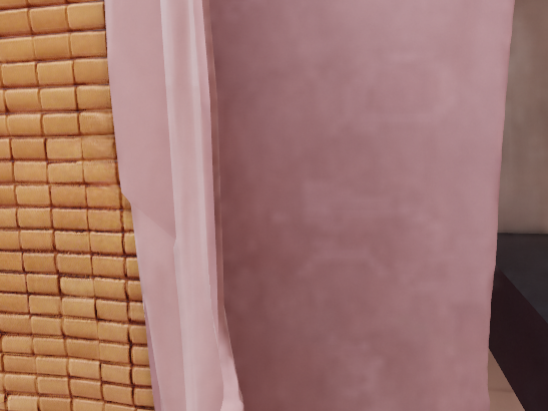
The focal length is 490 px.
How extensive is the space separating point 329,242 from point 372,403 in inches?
5.77

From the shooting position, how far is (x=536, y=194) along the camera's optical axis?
0.892m

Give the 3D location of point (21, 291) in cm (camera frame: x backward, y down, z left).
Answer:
(-46.2, 8.4, 24.8)

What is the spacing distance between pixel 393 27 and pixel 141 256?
0.833 ft

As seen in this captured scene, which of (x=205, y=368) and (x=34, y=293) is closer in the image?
(x=205, y=368)

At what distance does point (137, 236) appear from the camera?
39.0 cm

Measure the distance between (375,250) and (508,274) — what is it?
41.3 centimetres

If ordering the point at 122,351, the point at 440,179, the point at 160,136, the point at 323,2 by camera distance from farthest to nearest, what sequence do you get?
the point at 122,351
the point at 440,179
the point at 323,2
the point at 160,136

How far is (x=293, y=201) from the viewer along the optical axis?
39.7 centimetres

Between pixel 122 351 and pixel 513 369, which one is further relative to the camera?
pixel 513 369

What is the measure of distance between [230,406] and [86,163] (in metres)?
0.338

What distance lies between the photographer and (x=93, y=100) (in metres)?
0.407

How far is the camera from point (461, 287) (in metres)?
0.399

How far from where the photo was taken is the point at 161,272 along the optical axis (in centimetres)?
31.6

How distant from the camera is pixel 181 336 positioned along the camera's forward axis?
11.65 inches

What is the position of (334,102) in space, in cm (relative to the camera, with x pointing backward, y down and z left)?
(-37.3, -7.7, -4.4)

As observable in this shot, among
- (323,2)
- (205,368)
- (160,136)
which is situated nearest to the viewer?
(205,368)

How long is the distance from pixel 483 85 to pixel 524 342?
0.418m

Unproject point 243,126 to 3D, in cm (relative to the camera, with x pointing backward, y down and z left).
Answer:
(-38.7, -6.2, 2.4)

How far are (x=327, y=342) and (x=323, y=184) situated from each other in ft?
0.444

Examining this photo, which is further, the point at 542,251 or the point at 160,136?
the point at 542,251

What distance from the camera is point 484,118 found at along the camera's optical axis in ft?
1.205

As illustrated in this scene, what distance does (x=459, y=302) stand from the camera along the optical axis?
403mm
